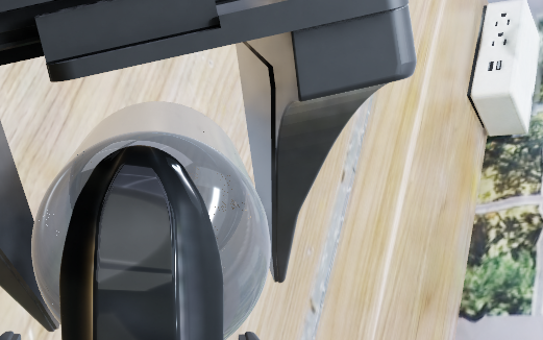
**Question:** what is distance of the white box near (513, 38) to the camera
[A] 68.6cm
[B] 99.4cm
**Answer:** B

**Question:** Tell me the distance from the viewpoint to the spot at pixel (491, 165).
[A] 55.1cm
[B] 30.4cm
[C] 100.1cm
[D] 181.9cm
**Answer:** C

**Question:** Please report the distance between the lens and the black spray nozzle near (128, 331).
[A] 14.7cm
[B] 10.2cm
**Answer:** A

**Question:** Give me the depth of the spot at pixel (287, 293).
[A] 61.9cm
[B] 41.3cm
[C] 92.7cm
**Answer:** A

